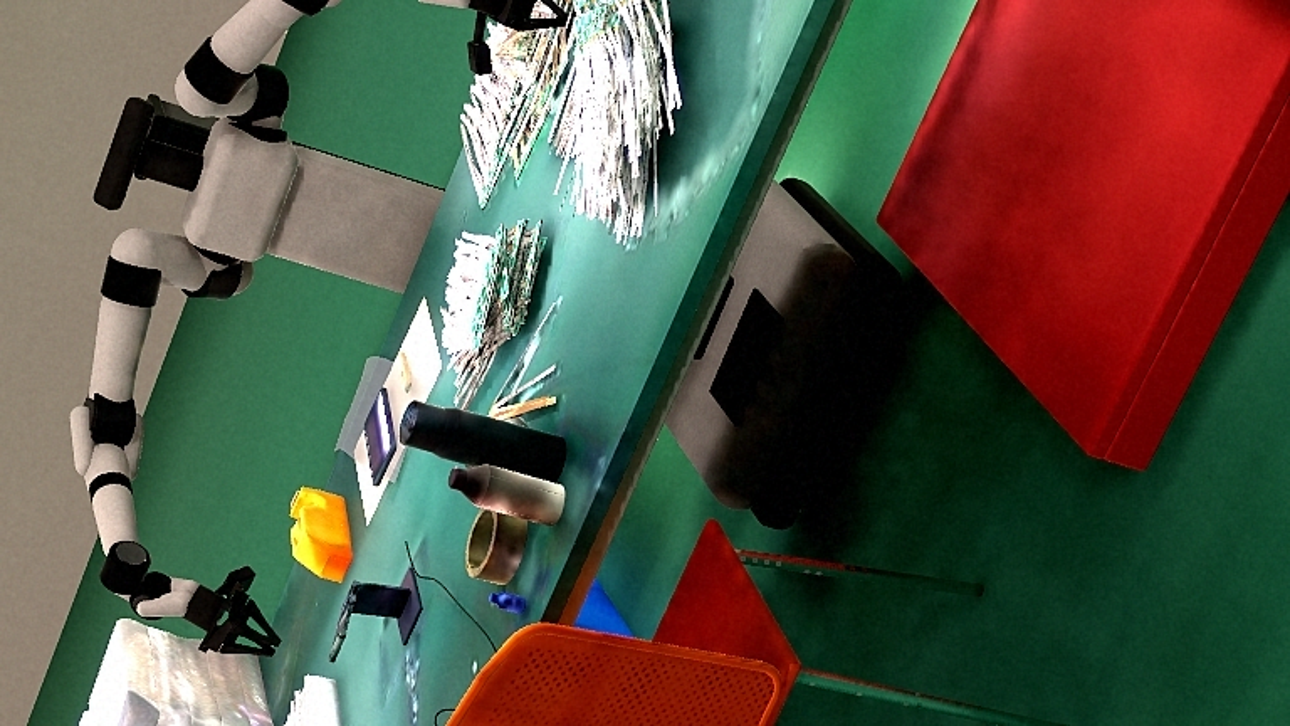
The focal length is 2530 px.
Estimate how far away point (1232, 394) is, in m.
3.30
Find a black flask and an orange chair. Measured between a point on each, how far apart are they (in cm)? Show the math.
Black flask: at (476, 447), depth ~ 315.6 cm
Orange chair: at (607, 679), depth ~ 309.4 cm
Offset in the image plane ~ 32.6 cm
Depth offset = 315.6 - 309.4 = 6.2 cm
Total distance = sqrt(offset in the image plane**2 + depth offset**2) = sqrt(32.6**2 + 6.2**2) = 33.2 cm
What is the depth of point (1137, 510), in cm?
342.4
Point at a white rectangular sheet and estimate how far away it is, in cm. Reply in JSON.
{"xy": [419, 345], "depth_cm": 388.9}
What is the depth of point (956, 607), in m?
3.79
